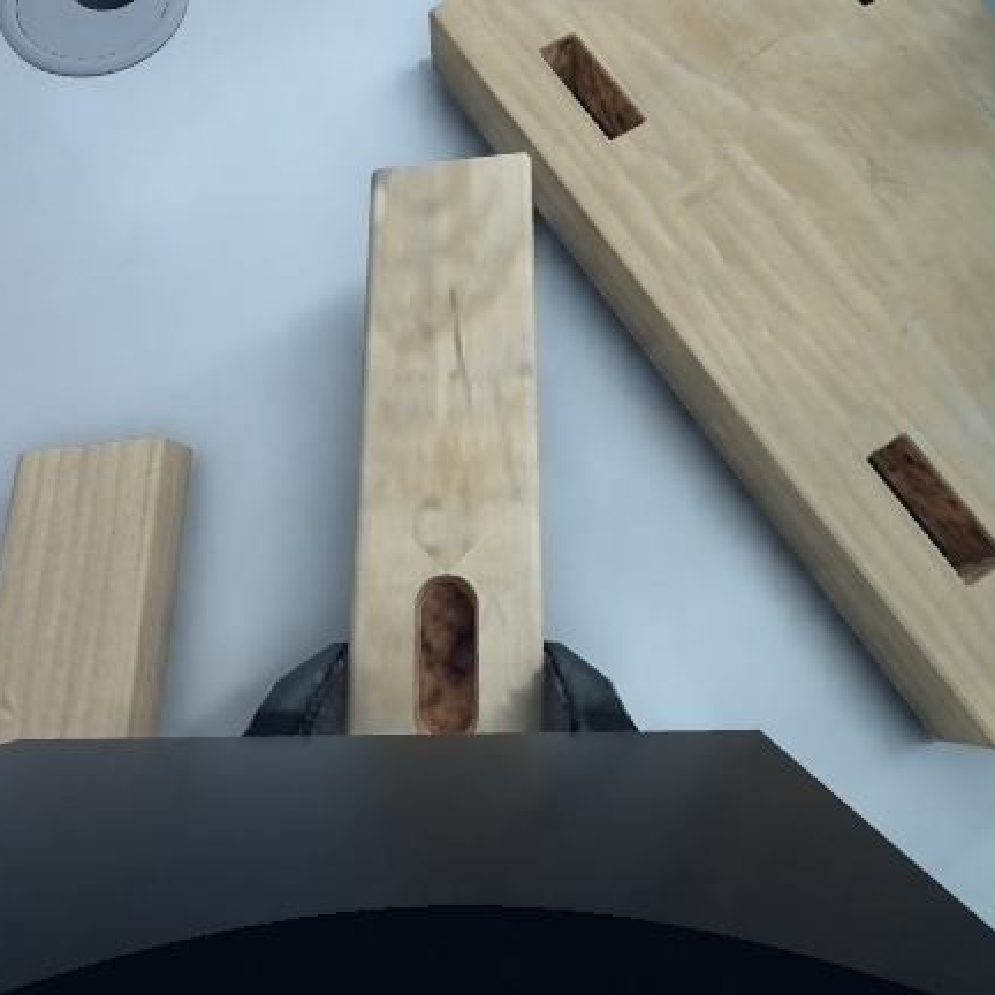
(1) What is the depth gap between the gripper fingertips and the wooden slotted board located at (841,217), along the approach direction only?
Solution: Along the gripper's pointing direction, the wooden slotted board located at (841,217) lies ahead of the fingertips by 93 millimeters.
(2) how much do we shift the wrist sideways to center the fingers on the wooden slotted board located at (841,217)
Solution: The side-to-side move that centers the gripper on the wooden slotted board located at (841,217) is 102 millimeters to the right.
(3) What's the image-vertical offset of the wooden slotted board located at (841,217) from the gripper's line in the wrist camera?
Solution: In the gripper frame, the vertical correction needed to align with the wooden slotted board located at (841,217) is 63 millimeters up.
